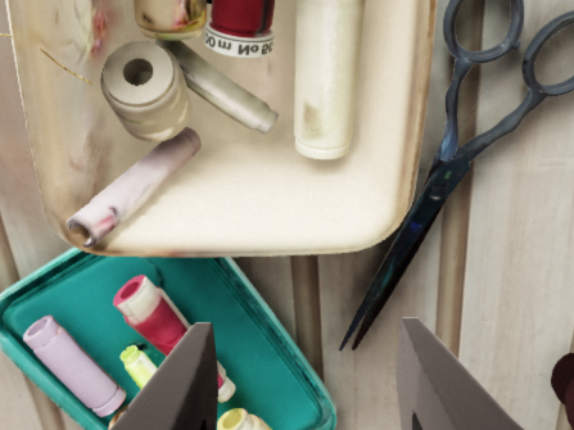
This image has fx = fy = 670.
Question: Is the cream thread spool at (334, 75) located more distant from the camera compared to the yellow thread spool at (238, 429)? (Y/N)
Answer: N

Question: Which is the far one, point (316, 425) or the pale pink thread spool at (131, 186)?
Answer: point (316, 425)

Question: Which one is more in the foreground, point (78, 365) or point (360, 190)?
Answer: point (360, 190)

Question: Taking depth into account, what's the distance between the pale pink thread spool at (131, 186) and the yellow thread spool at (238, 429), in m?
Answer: ~0.116 m

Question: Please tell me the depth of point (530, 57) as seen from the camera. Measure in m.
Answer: ~0.208 m

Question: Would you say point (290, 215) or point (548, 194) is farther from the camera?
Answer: point (548, 194)

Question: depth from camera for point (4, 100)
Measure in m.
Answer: ~0.222 m

